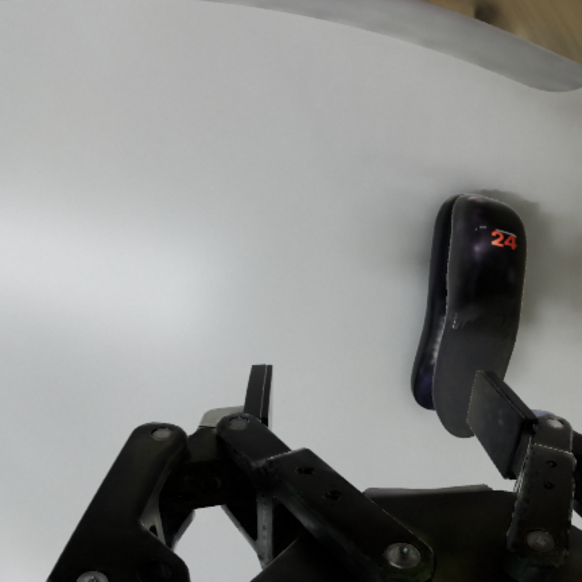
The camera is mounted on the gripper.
Query: For the black stapler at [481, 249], what's the left/right correction for the gripper? Answer in m.
Result: right: 0.064 m
Query: Left or right: which way must the jaws travel to line up with the spot at [93, 403]?
Result: left
Query: Gripper aimed at the spot at [244, 272], within 0.02 m? (Y/N)
Result: N
Query: What is the full left/right, up/down, forward/back move of the jaws toward the spot at [252, 554]? Answer in m.
Result: left: 0.057 m, down: 0.207 m, forward: 0.113 m
Query: Tell me the distance between the camera and the black stapler. Answer in m.
Result: 0.209 m
